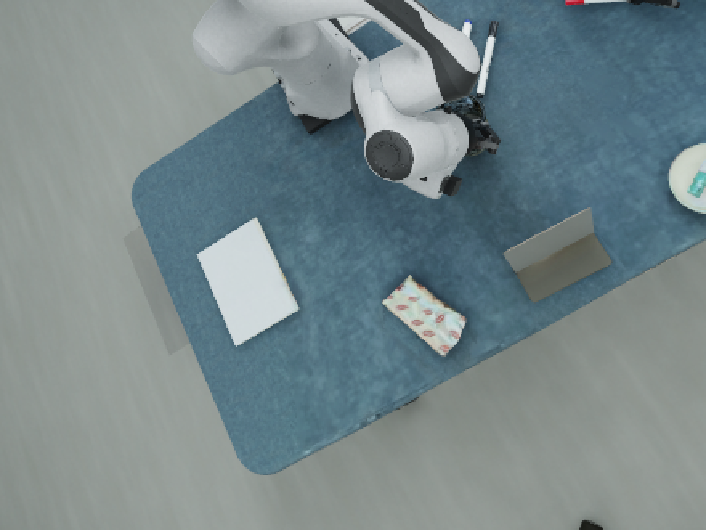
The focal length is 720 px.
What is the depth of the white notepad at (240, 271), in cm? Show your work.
Physical size ≈ 21.0 cm
Edges: (224, 236), (267, 327)
Size in pixels = √((267 − 224)² + (327 − 236)²) = 101 px
Distance from the camera = focal length × physical size / size in pixels = 720 × 21.0 / 101 = 149.7 cm
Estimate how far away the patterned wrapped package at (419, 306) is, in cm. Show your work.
Physical size ≈ 14.2 cm
Edges: (397, 287), (457, 340)
Size in pixels = √((457 − 397)² + (340 − 287)²) = 80 px
Distance from the camera = focal length × physical size / size in pixels = 720 × 14.2 / 80 = 127.8 cm
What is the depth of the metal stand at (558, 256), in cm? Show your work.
Physical size ≈ 14.7 cm
Edges: (518, 278), (596, 237)
Size in pixels = √((596 − 518)² + (278 − 237)²) = 88 px
Distance from the camera = focal length × physical size / size in pixels = 720 × 14.7 / 88 = 120.3 cm
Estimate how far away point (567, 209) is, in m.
1.251
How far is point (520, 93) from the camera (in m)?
1.331
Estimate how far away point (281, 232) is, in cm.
143.5
